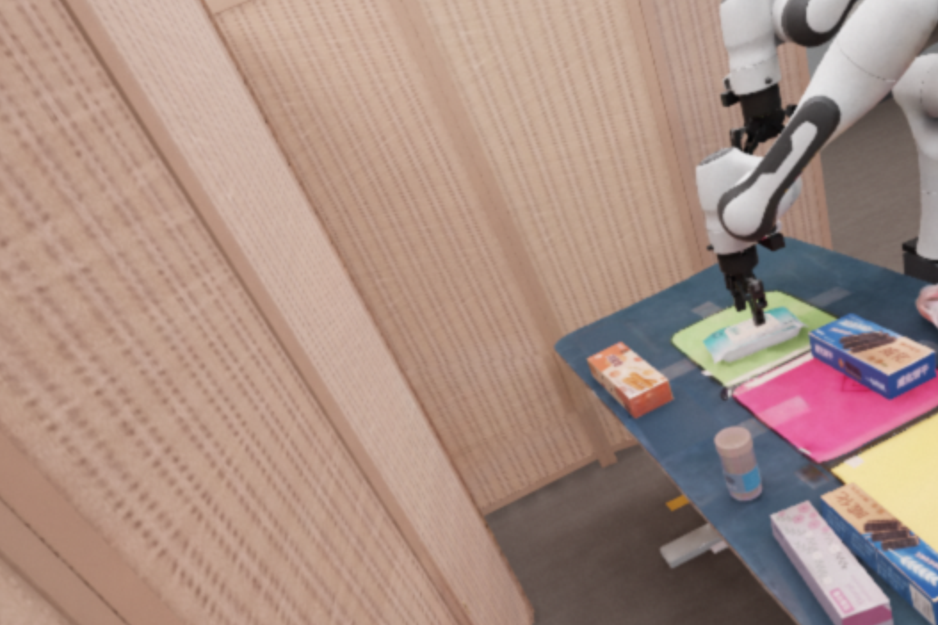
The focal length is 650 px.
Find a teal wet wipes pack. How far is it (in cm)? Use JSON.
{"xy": [719, 348], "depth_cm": 133.7}
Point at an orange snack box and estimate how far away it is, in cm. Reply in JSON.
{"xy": [650, 392], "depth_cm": 127.8}
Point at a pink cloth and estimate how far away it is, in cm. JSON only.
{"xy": [840, 426], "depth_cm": 107.3}
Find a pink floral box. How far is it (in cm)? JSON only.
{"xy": [803, 538], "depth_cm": 86.0}
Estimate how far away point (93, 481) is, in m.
0.516
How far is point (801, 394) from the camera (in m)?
1.177
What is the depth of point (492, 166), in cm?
182.5
